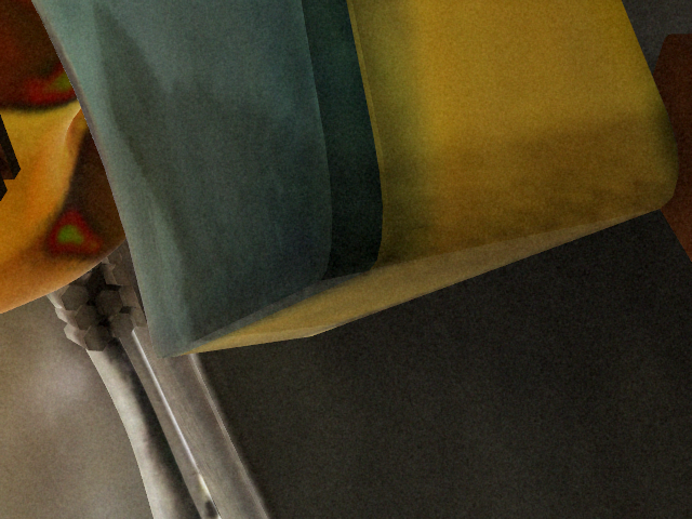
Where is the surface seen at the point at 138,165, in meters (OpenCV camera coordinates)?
(-0.025, -0.011, 0.082)

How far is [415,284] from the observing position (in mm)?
60

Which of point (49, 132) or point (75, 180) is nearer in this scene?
point (49, 132)

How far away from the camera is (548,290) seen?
0.260m

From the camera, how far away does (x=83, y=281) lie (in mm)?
229

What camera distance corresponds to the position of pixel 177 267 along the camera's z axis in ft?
0.242

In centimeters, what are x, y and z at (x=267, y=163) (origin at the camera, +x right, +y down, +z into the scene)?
(-0.5, -0.6, 4.3)

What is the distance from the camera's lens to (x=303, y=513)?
0.205 m

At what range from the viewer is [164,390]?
0.271 meters

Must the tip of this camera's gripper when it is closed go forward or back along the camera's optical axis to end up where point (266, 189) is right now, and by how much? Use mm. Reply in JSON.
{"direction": "back", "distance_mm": 27}

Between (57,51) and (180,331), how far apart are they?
0.169 ft

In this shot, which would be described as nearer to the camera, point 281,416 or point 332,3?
point 332,3

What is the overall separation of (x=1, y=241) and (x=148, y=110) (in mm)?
68

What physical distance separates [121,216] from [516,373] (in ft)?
0.587

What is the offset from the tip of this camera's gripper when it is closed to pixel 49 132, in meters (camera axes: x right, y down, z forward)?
(-0.050, -0.006, 0.049)

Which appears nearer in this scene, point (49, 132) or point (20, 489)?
point (49, 132)

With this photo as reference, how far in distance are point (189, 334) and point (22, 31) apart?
0.066 m

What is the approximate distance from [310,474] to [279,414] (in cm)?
2.1

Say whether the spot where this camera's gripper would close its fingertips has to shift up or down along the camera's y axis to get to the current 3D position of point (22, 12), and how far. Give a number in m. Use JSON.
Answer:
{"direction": "up", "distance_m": 0.022}

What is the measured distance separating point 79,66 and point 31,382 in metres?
0.204

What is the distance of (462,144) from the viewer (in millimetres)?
37

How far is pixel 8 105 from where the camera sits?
110 mm

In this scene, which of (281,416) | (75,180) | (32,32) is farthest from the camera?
(281,416)

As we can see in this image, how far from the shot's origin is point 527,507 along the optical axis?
0.235 meters

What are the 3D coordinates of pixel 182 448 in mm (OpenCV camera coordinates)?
(-66, 76, 275)

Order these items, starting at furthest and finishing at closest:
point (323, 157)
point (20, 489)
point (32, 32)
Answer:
point (20, 489), point (32, 32), point (323, 157)

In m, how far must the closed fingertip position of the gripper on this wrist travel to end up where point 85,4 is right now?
0.033
